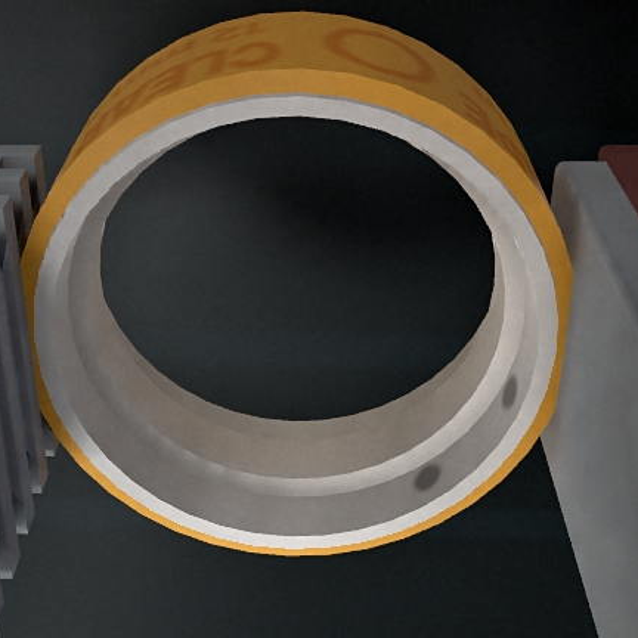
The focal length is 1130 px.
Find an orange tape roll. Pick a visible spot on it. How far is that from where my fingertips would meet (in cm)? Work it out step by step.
Where the fingertips would meet: pixel (297, 280), depth: about 7.7 cm
Orange tape roll: pixel (306, 58), depth: about 6.3 cm
Ahead = object depth - fingertip depth = 6.3 - 7.7 = -1.4 cm
Right of the fingertips: about 0.0 cm
Down from the fingertips: about -1.2 cm
Distance = sqrt(ahead^2 + right^2 + down^2) = sqrt((-1.4)^2 + 0.0^2 + (-1.2)^2) = 1.8 cm
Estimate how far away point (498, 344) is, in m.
0.07
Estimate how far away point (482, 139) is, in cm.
6.3
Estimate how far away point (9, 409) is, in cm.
6.5
